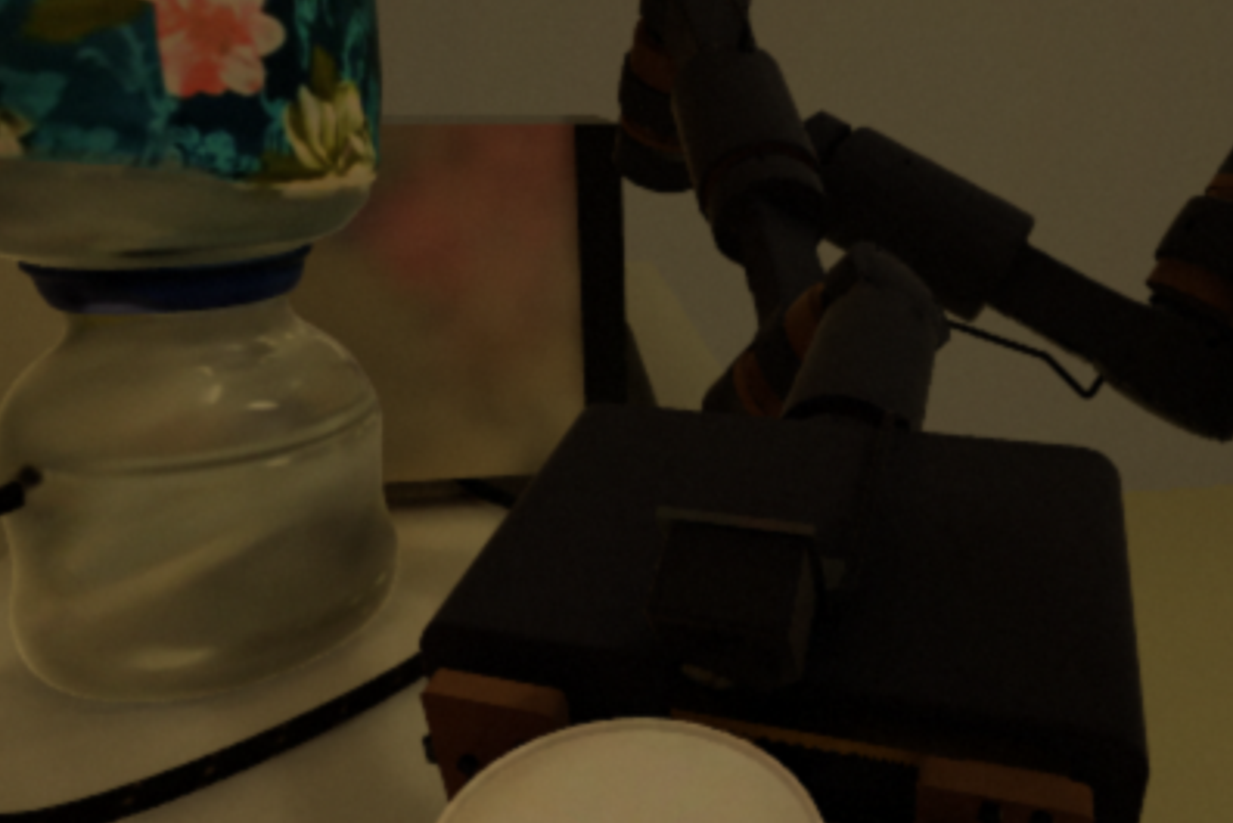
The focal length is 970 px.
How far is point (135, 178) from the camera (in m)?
0.51
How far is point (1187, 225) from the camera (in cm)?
52.8
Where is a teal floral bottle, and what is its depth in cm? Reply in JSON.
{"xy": [91, 57], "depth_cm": 49.3}
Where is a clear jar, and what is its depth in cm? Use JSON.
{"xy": [156, 535], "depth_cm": 57.1}
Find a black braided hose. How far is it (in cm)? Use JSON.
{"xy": [69, 818], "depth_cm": 48.7}
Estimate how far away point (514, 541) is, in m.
0.21
